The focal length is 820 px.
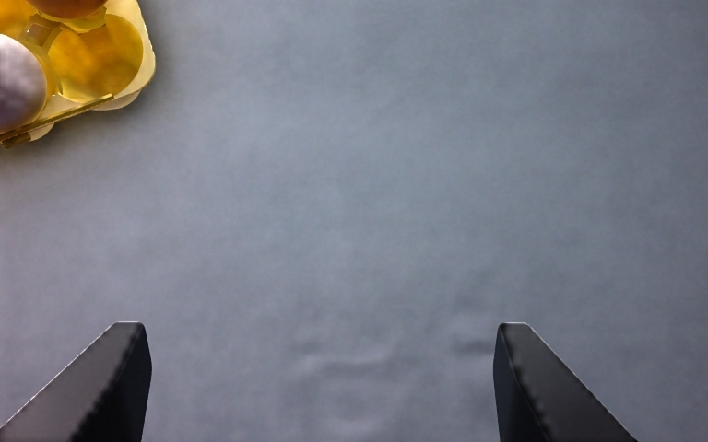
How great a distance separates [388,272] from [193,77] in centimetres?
13.3

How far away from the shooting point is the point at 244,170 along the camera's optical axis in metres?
0.364

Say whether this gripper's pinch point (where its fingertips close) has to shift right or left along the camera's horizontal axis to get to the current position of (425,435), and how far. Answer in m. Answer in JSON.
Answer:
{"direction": "right", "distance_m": 0.033}

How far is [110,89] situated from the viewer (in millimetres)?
383

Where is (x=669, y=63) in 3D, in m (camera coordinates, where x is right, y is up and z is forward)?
(0.139, 0.069, 0.358)

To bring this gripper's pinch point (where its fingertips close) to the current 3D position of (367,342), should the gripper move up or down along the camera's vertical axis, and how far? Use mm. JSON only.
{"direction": "down", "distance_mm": 30}

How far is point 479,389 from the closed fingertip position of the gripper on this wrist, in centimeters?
21.3

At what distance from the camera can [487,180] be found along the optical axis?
350 mm

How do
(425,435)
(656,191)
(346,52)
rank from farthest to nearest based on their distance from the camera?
(346,52), (656,191), (425,435)

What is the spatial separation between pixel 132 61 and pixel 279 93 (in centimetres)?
7.3

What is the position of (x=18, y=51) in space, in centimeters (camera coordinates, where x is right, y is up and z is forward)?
(-14.1, 7.2, 34.3)

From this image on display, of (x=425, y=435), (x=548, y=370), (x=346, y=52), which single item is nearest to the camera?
(x=548, y=370)

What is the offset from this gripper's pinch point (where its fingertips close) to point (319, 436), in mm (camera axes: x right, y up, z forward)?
(-9, -66, 201)

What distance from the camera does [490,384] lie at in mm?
323

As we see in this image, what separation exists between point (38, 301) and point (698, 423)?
275 millimetres

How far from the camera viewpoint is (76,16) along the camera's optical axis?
0.369 meters

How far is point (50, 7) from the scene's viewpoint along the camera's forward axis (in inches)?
14.11

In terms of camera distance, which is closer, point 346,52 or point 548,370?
point 548,370

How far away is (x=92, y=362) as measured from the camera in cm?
10.8

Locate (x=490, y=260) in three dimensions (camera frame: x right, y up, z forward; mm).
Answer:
(57, -16, 339)

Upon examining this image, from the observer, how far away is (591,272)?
332 mm

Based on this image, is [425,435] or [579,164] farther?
[579,164]

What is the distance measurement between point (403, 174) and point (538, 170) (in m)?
0.058

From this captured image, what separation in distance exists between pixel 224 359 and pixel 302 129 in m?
0.108

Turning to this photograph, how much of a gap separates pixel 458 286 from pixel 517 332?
22.3 centimetres

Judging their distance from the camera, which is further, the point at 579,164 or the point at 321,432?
the point at 579,164

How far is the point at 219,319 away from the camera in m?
0.343
